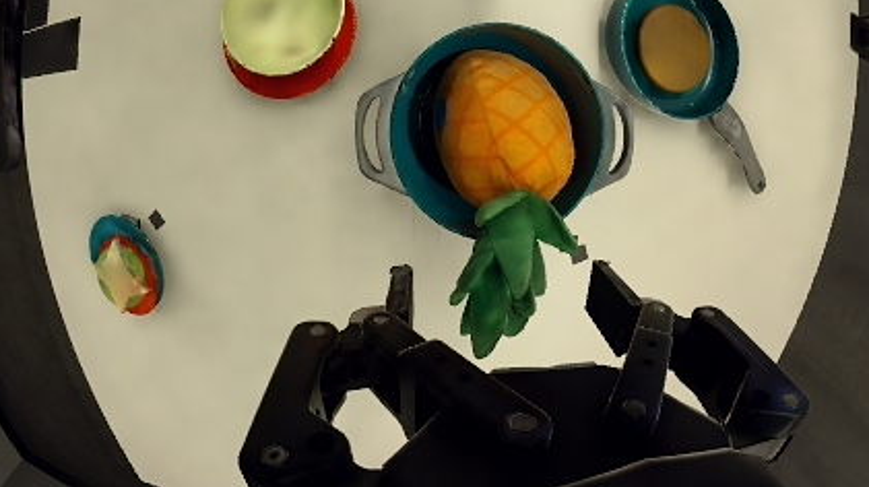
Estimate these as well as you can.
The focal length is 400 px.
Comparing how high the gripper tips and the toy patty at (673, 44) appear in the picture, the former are lower.
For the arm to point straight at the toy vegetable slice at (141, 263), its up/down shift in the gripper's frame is 4.6 centimetres down.
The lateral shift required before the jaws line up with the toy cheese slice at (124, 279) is 29.9 centimetres left.
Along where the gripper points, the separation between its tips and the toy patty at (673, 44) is 10.9 centimetres.
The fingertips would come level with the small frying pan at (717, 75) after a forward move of 11.9 centimetres.
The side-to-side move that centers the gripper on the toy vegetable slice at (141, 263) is 28.1 centimetres left.
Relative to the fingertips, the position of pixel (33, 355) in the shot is lower.
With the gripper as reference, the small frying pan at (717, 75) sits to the right.
